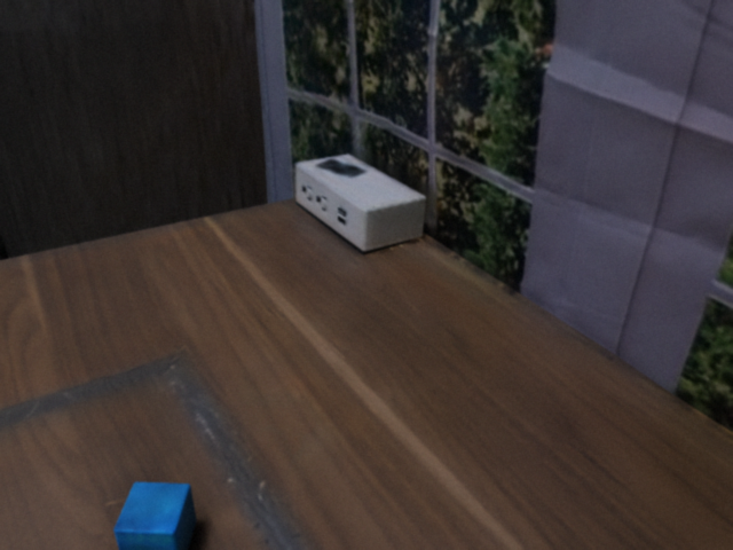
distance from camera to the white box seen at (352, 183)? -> about 59.8 centimeters
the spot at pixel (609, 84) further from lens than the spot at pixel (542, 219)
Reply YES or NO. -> NO
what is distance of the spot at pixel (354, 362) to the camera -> about 43.3 centimeters
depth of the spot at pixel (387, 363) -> about 43.3 centimeters
